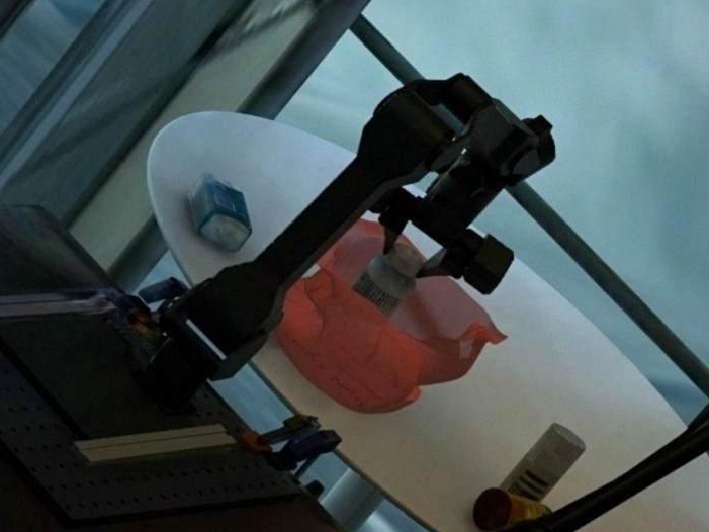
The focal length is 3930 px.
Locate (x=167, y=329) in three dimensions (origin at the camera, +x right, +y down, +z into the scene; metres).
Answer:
(-0.186, 0.063, 3.910)

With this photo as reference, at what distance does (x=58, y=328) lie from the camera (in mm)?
3899

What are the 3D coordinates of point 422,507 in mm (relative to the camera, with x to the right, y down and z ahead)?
(73, 260, 4229)

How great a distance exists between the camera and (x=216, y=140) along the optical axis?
469.8 cm

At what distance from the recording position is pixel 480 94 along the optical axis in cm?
396.7

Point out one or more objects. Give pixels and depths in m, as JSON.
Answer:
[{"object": "teal packet", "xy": [218, 222], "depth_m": 4.413}]

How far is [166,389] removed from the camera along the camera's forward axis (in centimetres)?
390.5

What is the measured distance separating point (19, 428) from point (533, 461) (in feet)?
2.681

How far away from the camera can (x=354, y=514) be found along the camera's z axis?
468.0 centimetres

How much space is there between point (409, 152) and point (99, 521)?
20.18 inches

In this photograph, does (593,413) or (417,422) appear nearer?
(417,422)

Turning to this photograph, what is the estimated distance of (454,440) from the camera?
4436mm

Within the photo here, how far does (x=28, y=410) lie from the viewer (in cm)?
374.0

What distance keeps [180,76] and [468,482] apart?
5.938 feet

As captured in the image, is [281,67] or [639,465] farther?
[281,67]

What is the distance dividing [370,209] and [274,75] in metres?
1.583

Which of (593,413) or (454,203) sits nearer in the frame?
(454,203)

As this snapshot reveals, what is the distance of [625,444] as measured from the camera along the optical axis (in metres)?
4.776
